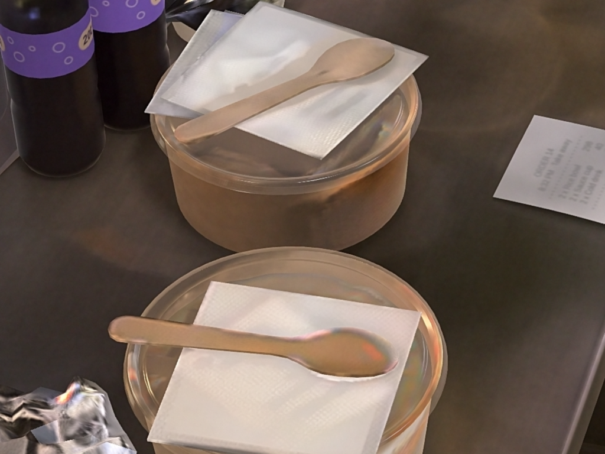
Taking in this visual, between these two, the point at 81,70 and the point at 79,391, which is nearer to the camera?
the point at 79,391

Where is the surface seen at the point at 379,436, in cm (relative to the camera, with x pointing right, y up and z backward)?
(3.4, -9.1, -91.7)

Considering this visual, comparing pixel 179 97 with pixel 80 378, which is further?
pixel 179 97

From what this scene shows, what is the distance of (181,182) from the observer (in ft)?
3.621

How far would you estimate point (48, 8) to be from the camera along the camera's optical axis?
1079 mm

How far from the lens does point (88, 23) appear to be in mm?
1106

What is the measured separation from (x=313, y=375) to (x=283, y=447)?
1.83 inches

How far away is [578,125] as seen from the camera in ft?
3.841

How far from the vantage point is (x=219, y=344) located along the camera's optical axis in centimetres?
96.3

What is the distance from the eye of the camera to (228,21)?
1.161 metres

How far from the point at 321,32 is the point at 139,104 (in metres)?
0.110

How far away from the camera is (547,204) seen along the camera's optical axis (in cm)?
111.9

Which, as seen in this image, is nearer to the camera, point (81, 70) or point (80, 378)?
point (80, 378)

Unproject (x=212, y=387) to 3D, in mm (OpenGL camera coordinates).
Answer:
(-40, -72, -943)

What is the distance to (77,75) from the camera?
1113 millimetres

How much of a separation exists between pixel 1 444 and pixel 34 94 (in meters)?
0.244

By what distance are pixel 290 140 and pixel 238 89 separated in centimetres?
5.3
